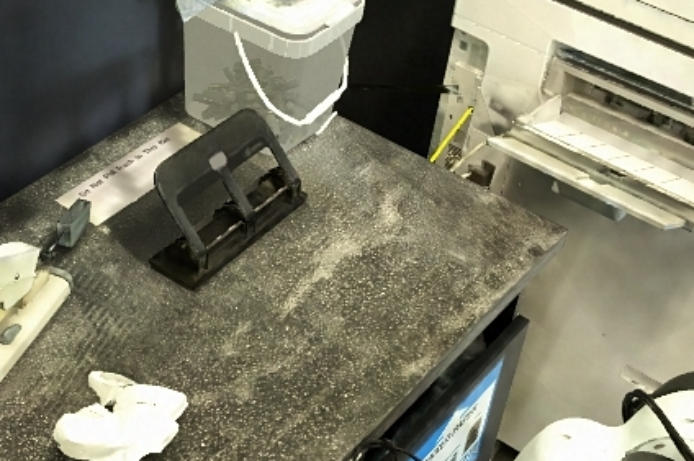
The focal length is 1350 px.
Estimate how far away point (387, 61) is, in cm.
276.4
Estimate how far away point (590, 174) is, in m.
2.024
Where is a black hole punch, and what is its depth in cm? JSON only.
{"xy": [249, 134], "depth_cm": 189.4}
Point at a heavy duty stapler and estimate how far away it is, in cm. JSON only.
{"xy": [10, 277], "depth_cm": 162.5}
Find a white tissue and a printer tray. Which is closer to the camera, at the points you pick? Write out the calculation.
White tissue: at (72, 437), depth ≈ 147.5 cm
Printer tray: at (536, 159), depth ≈ 198.9 cm
Depths: 147.5 < 198.9
Closer to the camera: white tissue
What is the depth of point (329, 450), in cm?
158.8
